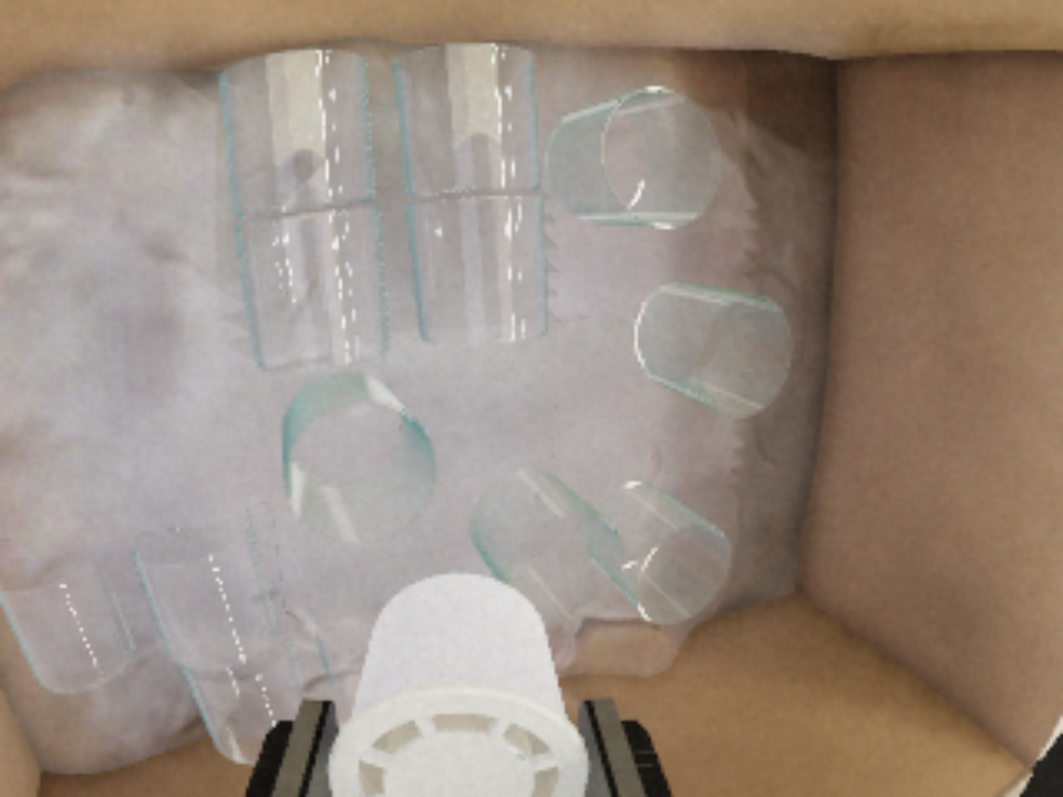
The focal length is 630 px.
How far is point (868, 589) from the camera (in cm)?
32.8
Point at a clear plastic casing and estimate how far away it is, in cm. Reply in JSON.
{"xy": [682, 134], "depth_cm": 22.6}
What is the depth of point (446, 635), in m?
0.139
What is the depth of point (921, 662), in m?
0.289
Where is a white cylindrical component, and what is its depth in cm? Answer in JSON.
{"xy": [460, 775], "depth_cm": 12.5}
